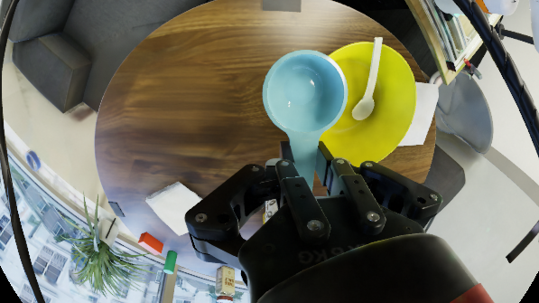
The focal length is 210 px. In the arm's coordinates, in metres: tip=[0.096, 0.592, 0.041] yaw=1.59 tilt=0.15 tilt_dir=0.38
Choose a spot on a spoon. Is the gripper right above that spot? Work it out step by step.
Spoon: pixel (366, 107)
Spot straight below the gripper: (279, 99)
Error right in the picture ≈ 0.134 m
Error up in the picture ≈ -0.007 m
Picture right, in the arm's axes = (cos(yaw), sin(yaw)) = (cos(1.59), sin(1.59)) = (-0.019, 1.000)
Picture up, in the arm's axes = (-sin(yaw), cos(yaw)) = (-1.000, -0.019)
Move = error right × picture right + error up × picture up = 0.134 × (-0.019, 1.000) + (-0.007) × (-1.000, -0.019) = (0.004, 0.134) m
Target = tip + move = (0.096, 0.592) + (0.004, 0.134) = (0.100, 0.726) m
Distance to move = √(0.004² + 0.134²) = 0.134 m
Lined up (within 0.02 m)? 0.134 ≥ 0.02, so no
